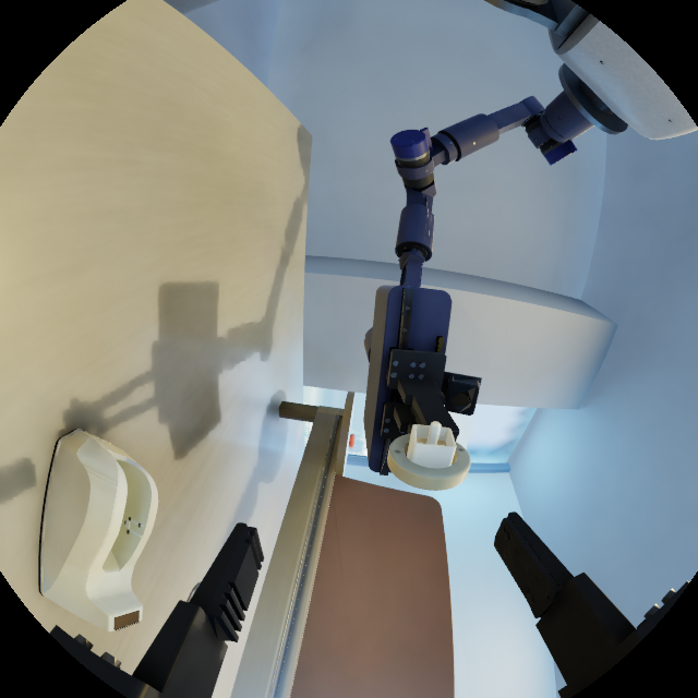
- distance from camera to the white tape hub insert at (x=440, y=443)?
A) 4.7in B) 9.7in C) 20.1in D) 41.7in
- A
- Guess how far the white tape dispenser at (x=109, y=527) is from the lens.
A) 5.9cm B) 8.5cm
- B
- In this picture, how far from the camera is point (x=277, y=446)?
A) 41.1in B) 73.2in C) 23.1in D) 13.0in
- C
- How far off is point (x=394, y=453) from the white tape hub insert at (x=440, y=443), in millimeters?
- 22mm
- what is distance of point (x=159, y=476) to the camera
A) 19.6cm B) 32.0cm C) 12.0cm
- A
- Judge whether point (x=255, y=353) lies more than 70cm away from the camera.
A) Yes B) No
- B
